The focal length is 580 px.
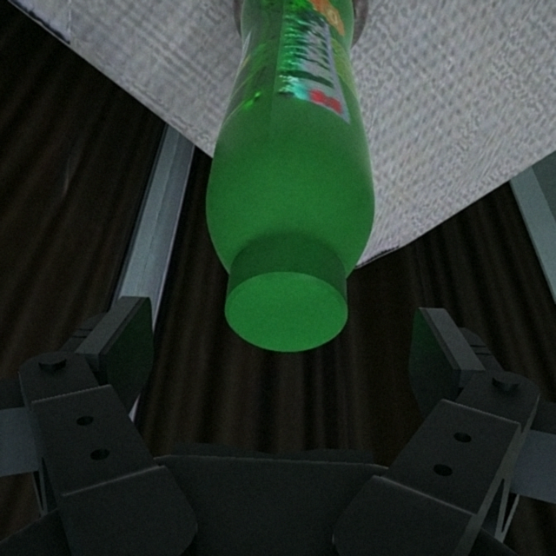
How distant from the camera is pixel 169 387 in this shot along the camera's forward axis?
48.7 centimetres

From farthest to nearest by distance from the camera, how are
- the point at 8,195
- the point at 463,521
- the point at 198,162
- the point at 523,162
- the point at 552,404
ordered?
the point at 198,162, the point at 523,162, the point at 8,195, the point at 552,404, the point at 463,521

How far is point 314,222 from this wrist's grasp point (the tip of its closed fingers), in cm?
4.8

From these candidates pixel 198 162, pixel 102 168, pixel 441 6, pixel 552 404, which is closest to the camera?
pixel 552 404

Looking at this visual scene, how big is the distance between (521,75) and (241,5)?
0.751 ft

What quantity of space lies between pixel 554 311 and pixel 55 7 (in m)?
0.58

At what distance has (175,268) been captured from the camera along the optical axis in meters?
0.58

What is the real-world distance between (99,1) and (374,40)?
0.661ft

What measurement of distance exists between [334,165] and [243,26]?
158 millimetres

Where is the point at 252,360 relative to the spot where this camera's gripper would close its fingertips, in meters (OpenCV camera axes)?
(-0.024, 0.060, 0.366)

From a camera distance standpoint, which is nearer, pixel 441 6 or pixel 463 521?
pixel 463 521

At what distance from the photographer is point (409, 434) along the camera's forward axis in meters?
0.51

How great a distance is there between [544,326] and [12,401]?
2.058 feet

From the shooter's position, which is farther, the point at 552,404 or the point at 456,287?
the point at 456,287

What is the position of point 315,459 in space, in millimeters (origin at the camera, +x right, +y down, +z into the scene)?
(6, 28, 89)

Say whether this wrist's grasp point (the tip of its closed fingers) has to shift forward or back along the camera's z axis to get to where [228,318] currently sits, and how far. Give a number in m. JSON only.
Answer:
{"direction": "forward", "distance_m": 0.033}

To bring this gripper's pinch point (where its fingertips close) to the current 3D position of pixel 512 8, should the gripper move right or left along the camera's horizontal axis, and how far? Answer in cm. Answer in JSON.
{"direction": "right", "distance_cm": 16.4}

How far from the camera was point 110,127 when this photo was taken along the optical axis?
0.62 meters

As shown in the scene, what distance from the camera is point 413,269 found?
25.56 inches

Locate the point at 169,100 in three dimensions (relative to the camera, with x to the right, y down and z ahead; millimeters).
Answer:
(-88, -145, 471)

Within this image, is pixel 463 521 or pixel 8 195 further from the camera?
pixel 8 195

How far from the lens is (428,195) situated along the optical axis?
0.53 metres

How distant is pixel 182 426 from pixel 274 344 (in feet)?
0.97

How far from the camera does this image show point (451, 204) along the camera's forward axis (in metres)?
0.54

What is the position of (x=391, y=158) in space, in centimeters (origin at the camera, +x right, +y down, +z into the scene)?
(9.9, -10.4, 50.3)

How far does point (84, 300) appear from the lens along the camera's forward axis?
1.636ft

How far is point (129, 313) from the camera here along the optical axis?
0.14 m
